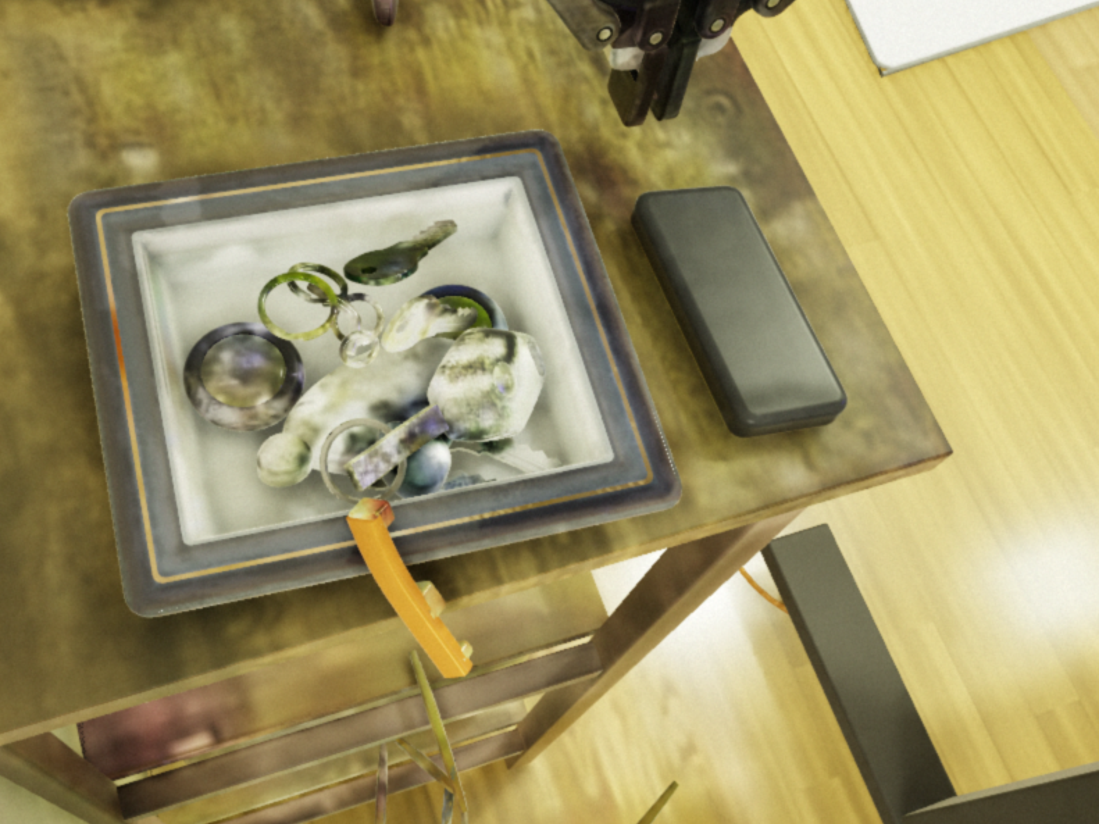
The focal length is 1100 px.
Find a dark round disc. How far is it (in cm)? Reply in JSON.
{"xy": [249, 381], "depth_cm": 34.1}
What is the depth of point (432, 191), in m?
0.36
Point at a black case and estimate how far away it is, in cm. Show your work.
Position in the image: (723, 292)
Edges: (675, 188), (796, 430)
Apparent size = √((796 − 675)² + (430 − 188)²) = 271 px
Physical size ≈ 9.6 cm
Distance from the camera = focal length × physical size ÷ apparent size = 1100 × 9.6 ÷ 271 = 39.0 cm
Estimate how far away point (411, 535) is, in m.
0.32
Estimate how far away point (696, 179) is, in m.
0.41
